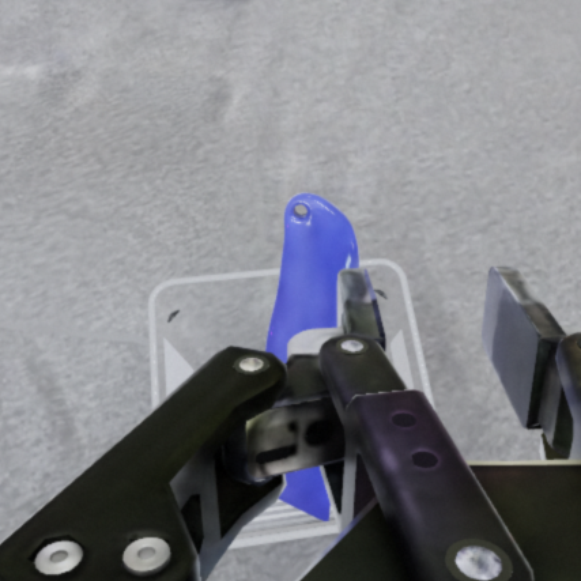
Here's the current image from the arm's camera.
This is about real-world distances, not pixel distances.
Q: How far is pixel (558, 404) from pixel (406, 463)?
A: approximately 54 millimeters
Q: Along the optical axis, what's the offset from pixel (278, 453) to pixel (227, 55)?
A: approximately 296 millimeters
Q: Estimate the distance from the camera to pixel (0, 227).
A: approximately 367 millimeters
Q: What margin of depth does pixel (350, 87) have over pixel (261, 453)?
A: approximately 292 millimeters
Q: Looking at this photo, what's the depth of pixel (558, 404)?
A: approximately 128 millimeters
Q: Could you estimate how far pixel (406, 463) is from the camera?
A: approximately 88 millimeters
